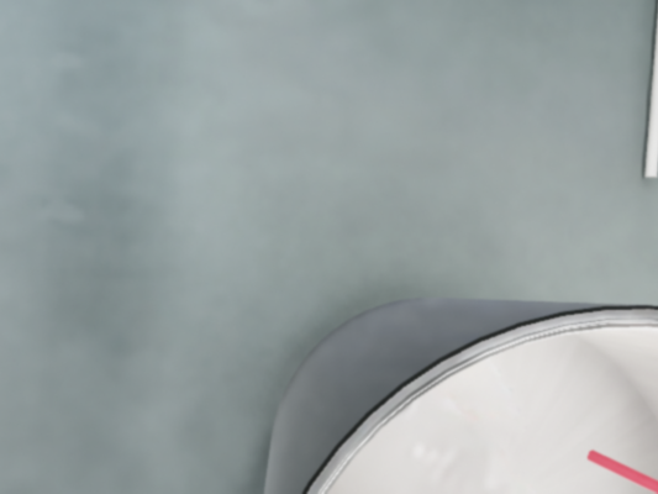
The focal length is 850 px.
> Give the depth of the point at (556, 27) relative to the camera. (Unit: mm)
~266 millimetres
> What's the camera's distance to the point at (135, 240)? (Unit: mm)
~257 millimetres
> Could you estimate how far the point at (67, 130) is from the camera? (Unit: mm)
~257 millimetres
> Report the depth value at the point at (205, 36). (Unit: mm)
~261 millimetres
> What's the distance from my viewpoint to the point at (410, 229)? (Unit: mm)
~260 millimetres
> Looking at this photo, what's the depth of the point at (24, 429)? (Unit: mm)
~252 millimetres
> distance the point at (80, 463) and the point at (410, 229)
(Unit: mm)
~121 millimetres
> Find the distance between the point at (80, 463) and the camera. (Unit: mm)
~252 millimetres
